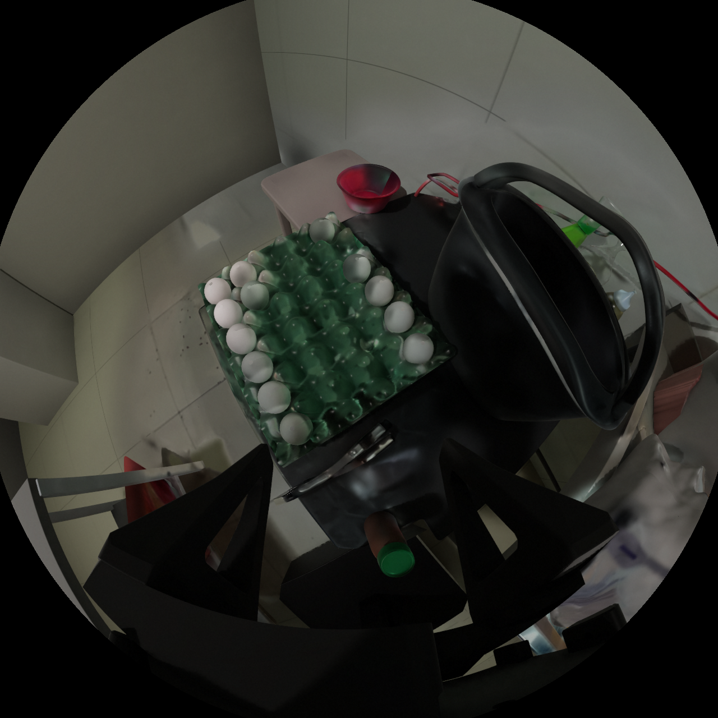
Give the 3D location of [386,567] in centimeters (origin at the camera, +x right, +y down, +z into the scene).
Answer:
(3.1, 23.8, 22.9)

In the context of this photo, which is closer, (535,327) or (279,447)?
(535,327)

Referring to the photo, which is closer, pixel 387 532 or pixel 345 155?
pixel 387 532

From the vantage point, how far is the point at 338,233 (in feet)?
1.35

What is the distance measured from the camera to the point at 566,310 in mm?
309

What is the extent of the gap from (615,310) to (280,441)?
2.022ft

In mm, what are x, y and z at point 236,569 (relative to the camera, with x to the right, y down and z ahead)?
(-45, 77, 65)

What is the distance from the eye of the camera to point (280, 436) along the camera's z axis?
32.2cm

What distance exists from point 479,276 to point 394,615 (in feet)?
3.67

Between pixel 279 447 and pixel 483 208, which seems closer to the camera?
pixel 483 208

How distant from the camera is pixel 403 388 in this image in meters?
0.34

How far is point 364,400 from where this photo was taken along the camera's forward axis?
0.34m

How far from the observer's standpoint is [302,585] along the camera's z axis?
2.287 feet

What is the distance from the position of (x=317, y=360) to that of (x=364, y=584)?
92.4 centimetres

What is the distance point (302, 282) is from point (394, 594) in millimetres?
1091

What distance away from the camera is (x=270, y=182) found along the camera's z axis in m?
0.56

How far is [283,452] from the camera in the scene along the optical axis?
298 millimetres
